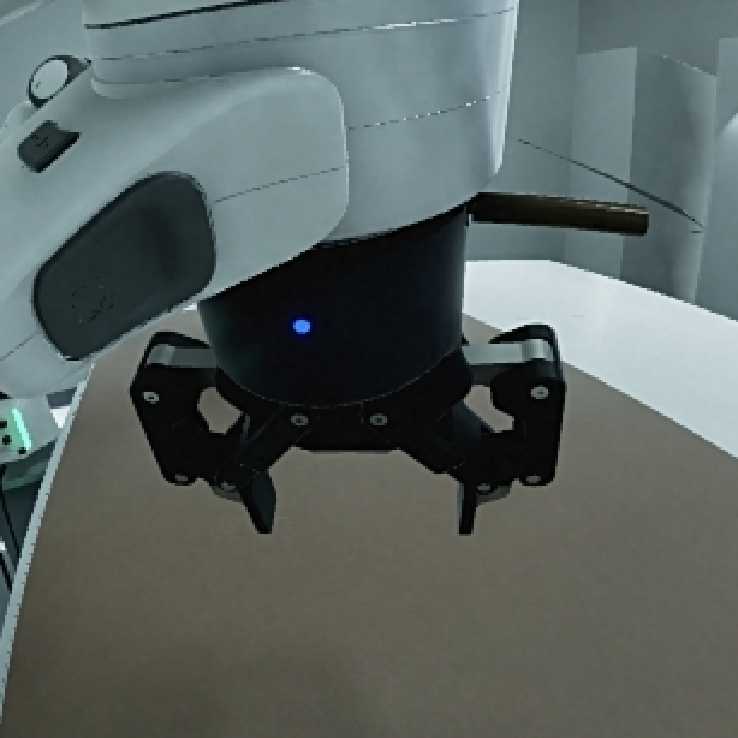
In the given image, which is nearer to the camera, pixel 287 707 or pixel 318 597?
pixel 287 707

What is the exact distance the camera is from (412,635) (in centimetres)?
36.9

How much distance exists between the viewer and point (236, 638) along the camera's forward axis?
1.222ft

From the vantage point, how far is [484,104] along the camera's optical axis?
0.337 ft

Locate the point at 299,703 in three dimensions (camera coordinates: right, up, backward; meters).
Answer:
(-0.048, -0.202, -0.314)

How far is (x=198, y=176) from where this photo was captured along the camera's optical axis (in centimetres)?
8.4

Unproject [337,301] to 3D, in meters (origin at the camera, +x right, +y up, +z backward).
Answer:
(-0.007, 0.015, -0.125)

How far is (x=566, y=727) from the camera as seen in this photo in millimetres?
282

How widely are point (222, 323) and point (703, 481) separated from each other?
597 millimetres

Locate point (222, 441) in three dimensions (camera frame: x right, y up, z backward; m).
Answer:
(-0.059, -0.027, -0.228)

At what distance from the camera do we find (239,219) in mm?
93

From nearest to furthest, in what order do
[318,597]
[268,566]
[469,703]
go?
[469,703]
[318,597]
[268,566]

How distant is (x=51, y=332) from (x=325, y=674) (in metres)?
0.327

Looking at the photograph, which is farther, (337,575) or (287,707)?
(337,575)

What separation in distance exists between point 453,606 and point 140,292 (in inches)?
14.60

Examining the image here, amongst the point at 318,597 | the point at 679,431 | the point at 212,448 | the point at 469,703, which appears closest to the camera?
the point at 212,448

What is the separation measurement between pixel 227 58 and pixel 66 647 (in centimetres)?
42.8

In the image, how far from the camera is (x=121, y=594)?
421mm

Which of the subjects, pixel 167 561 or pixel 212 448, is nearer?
pixel 212 448

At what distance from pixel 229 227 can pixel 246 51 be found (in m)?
0.029

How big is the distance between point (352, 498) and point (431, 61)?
1.622ft

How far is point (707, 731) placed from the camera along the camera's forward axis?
0.261 meters

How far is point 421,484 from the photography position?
57.1 cm
